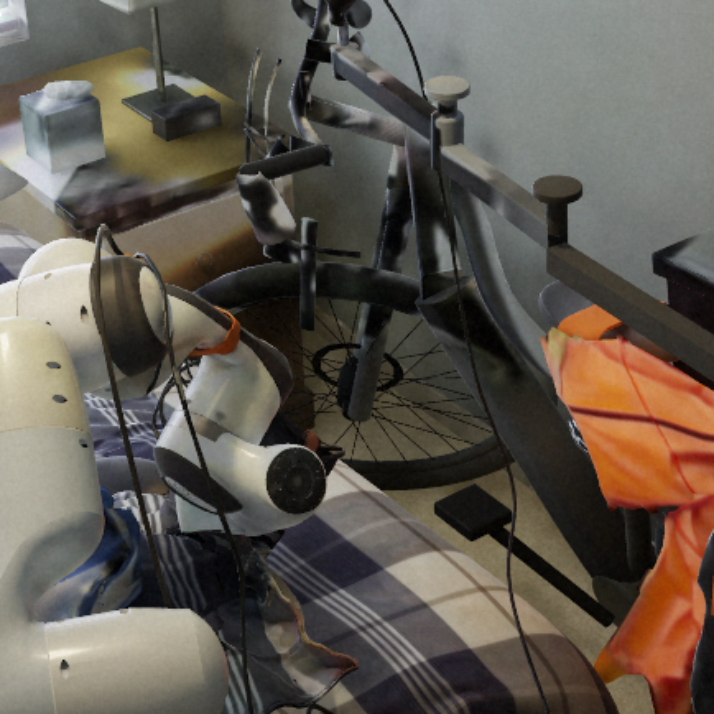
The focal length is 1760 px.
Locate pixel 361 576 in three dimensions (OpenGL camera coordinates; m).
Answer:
(0.005, -0.267, -2.162)

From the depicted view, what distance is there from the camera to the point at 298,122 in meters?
2.543

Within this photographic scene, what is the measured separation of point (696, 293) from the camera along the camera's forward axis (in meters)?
2.122

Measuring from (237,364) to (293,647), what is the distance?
31.5 cm

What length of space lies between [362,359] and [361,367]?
0.055ft

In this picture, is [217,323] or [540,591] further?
[540,591]

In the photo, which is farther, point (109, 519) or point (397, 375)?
point (397, 375)

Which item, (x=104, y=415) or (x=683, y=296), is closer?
(x=683, y=296)

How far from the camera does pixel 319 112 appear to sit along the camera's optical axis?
2607 millimetres

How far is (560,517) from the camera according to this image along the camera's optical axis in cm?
274.8

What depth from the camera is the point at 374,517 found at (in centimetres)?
225.3

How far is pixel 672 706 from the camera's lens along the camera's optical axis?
2.123 meters

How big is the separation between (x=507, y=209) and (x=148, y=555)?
62.3 cm

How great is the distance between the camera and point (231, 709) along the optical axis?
180.5 cm

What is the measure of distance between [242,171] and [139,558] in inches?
28.03

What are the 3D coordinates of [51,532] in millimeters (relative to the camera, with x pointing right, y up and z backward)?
(-227, -130, -1319)

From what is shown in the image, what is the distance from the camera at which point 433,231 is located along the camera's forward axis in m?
2.684
